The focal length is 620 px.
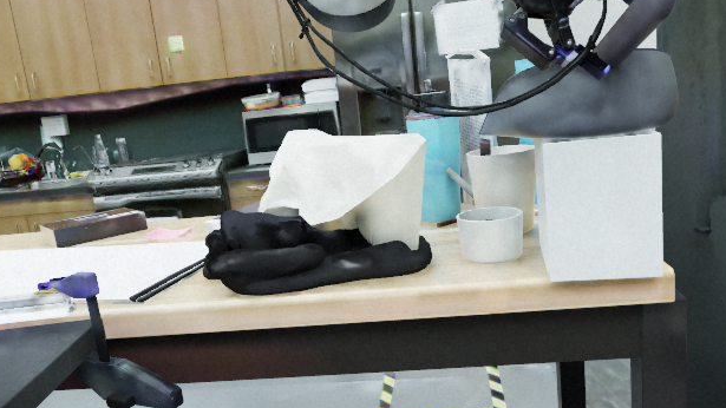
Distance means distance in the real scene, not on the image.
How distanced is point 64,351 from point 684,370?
679 mm

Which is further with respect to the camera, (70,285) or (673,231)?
(673,231)

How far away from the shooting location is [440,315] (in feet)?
2.354

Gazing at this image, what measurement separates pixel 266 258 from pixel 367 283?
0.412 feet

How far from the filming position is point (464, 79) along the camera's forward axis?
3.749 feet

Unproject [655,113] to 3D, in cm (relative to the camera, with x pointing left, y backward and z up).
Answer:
(-29.7, -63.8, 9.1)

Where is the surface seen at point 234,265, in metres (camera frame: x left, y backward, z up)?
(0.152, -0.733, -0.074)

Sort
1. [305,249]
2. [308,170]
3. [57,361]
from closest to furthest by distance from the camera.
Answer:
[57,361] < [305,249] < [308,170]

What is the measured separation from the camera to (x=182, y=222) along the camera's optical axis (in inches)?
51.95

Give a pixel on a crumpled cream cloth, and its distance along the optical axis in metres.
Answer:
(350, 198), 0.786 metres

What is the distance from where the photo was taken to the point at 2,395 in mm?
526

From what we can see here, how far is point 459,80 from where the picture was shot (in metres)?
1.169

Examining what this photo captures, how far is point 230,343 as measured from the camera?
2.539 ft

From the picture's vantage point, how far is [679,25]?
1.205 meters

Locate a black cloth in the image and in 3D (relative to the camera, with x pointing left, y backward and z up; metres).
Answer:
(290, 263), at (0.086, -0.743, -0.072)

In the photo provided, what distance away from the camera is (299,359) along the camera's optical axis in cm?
76.8

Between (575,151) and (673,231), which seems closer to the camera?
(575,151)

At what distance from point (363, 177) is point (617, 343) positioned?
36.5 cm

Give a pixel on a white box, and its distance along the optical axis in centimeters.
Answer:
[587,185], 65.6 centimeters

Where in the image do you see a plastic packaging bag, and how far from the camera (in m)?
(471, 73), 1.108 m

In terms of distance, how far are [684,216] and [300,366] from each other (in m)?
0.883
